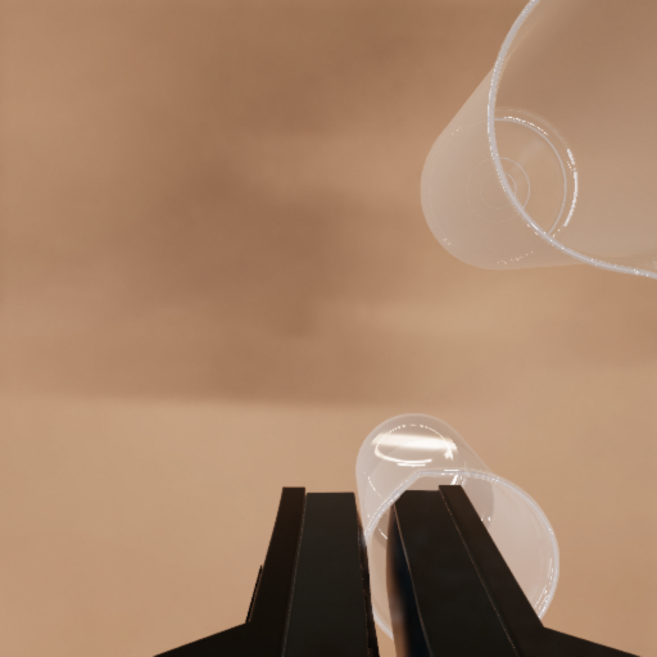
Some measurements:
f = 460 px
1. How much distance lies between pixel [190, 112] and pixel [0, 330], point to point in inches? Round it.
5 inches.
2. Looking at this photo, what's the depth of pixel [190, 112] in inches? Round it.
8 inches.
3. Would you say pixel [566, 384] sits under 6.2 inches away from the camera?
No.
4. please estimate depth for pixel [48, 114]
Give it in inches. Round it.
8 inches.
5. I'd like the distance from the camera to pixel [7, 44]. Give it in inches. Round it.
8 inches.
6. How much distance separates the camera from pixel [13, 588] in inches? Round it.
9 inches.
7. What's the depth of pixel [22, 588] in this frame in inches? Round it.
9 inches.
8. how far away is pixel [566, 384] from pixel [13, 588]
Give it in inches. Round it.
11 inches.
